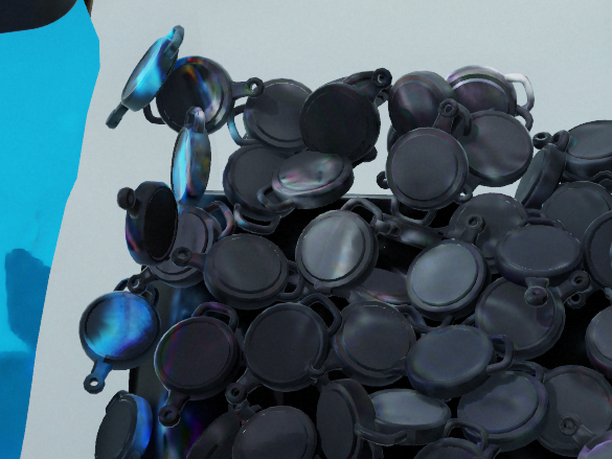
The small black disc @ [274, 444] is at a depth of 417mm.
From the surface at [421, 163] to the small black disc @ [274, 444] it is 101mm.
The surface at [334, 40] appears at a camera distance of 473mm.
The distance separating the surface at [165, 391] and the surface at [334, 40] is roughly 124mm.
